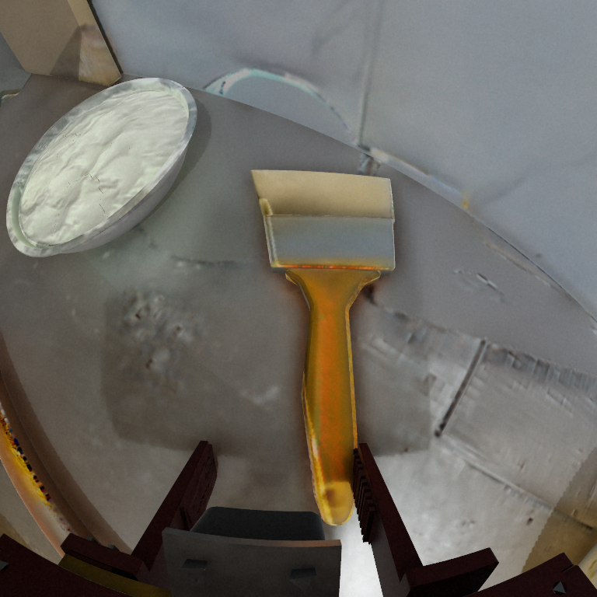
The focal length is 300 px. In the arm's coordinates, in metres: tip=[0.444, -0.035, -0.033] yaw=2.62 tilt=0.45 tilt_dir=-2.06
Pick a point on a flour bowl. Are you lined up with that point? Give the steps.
Flour bowl: at (146, 201)
Spot straight below the gripper: (283, 461)
Offset right in the picture: about -0.077 m
Offset up in the picture: about 0.130 m
Picture right, in the arm's axes = (cos(yaw), sin(yaw)) = (cos(2.62), sin(2.62)) = (-0.867, 0.498)
Picture up, in the arm's axes = (-sin(yaw), cos(yaw)) = (-0.498, -0.867)
Move = offset right * picture right + offset up * picture up = -0.077 * (-0.867, 0.498) + 0.130 * (-0.498, -0.867) = (0.002, -0.151) m
New position = tip + move = (0.444, -0.035) + (0.002, -0.151) = (0.446, -0.186) m
Length of the move = sqrt(0.002^2 + (-0.151)^2) = 0.151 m
Lined up (within 0.02 m)? 0.151 >= 0.02, so no
